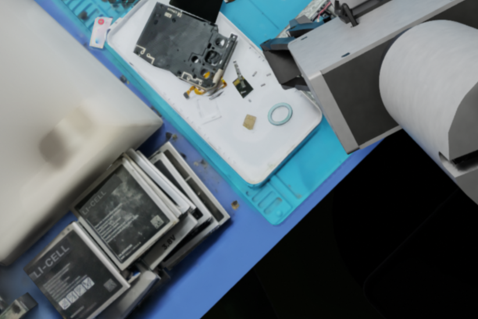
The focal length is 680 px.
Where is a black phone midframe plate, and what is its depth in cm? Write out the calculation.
Pixel: (167, 36)
Edges: (153, 8), (234, 49)
Size in pixels = sqrt((234 - 153)^2 + (49 - 8)^2) = 91 px
Physical size: about 7.1 cm
Depth = focal length * physical size / size in pixels = 680 * 7.1 / 91 = 53.1 cm
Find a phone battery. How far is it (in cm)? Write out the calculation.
Pixel: (74, 289)
Edges: (47, 244), (103, 309)
Size in pixels = sqrt((103 - 47)^2 + (309 - 244)^2) = 86 px
Physical size: about 6.1 cm
Depth = focal length * physical size / size in pixels = 680 * 6.1 / 86 = 48.2 cm
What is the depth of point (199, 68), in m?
0.518
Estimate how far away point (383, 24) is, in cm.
30.7
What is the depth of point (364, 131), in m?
0.297
